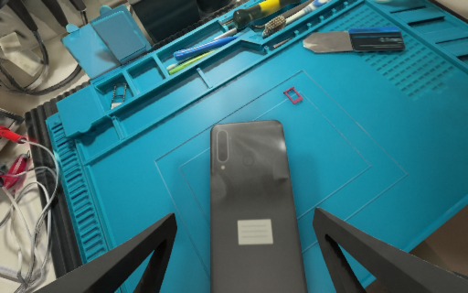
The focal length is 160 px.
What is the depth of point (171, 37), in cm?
23.1
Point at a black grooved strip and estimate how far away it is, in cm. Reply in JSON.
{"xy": [72, 259], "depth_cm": 15.4}
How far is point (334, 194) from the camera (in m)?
0.149
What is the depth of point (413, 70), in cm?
18.0
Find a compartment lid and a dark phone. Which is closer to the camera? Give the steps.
Compartment lid: at (123, 28), depth ≈ 19.1 cm
Dark phone: at (245, 200), depth ≈ 14.6 cm
Depths: 14.6 < 19.1
Answer: dark phone
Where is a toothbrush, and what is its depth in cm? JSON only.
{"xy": [314, 5], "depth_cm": 21.0}
